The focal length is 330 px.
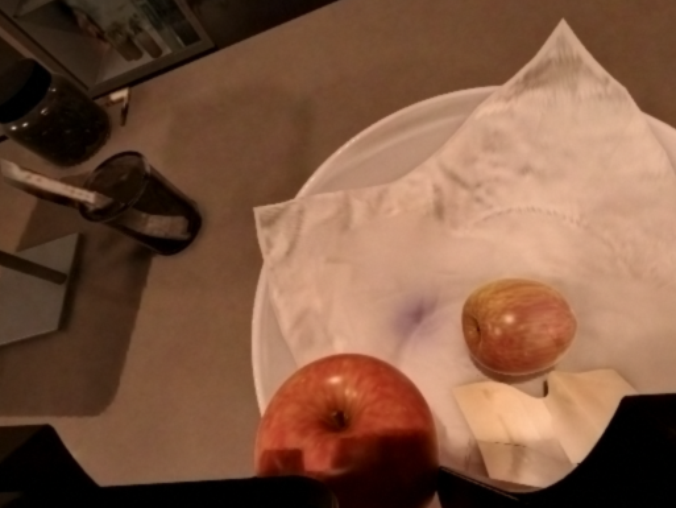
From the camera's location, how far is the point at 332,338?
0.272 m

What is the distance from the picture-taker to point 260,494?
3.3 cm

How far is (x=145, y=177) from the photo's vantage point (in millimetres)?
404

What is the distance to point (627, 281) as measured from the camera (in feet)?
0.721

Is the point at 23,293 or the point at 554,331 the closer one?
the point at 554,331

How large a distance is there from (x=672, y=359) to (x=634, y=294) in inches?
1.77

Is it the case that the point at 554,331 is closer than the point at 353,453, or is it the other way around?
the point at 353,453

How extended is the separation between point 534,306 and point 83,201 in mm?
477

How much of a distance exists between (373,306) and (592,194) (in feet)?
0.598

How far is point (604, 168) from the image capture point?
0.692ft

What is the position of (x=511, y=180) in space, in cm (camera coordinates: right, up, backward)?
(13.2, 5.3, -24.6)

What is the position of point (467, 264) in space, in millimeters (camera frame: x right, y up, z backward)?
(117, -12, -292)

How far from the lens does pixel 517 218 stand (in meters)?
0.260

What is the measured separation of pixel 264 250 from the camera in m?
0.238

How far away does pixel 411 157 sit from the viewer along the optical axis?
0.253 meters

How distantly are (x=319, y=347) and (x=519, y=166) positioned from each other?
0.202 m

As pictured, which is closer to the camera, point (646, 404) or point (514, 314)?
point (646, 404)
